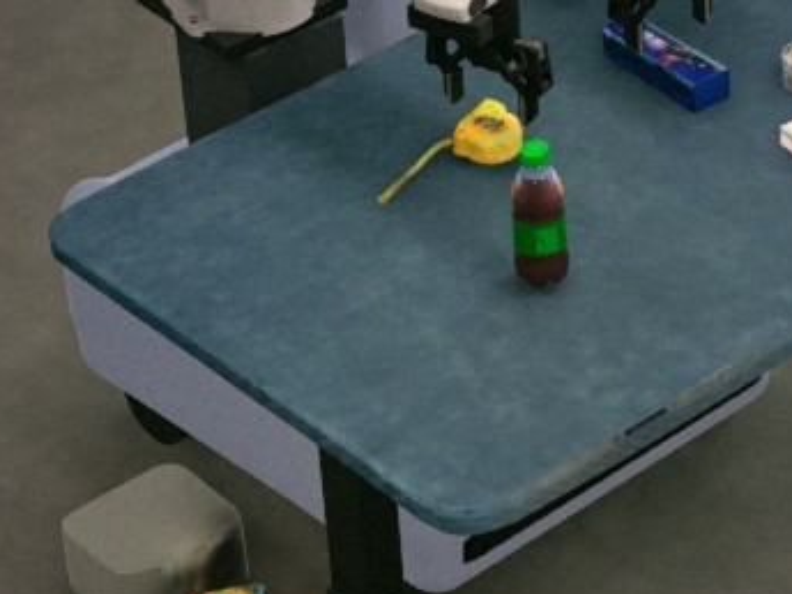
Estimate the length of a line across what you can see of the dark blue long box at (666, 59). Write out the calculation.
True size ~ 6.4 cm
Edges: (651, 84), (681, 37)
Size in the image = sqrt((681 - 651)**2 + (84 - 37)**2) = 56 px
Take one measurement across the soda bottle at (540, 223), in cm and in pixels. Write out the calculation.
True size ~ 5.6 cm
Edges: (511, 225), (566, 222)
Size in the image = sqrt((566 - 511)**2 + (225 - 222)**2) = 55 px
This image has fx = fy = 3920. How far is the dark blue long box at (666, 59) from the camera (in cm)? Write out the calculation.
Depth = focal length * true size / size in the image = 3920 * 6.4 / 56 = 448.0 cm
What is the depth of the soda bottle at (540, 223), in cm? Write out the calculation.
Depth = focal length * true size / size in the image = 3920 * 5.6 / 55 = 399.1 cm
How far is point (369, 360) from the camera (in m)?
3.96
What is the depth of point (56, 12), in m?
6.01
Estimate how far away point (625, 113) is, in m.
4.30
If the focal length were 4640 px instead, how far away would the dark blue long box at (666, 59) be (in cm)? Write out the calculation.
Depth = focal length * true size / size in the image = 4640 * 6.4 / 56 = 530.3 cm
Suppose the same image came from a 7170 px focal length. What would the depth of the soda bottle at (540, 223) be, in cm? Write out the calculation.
Depth = focal length * true size / size in the image = 7170 * 5.6 / 55 = 730.0 cm
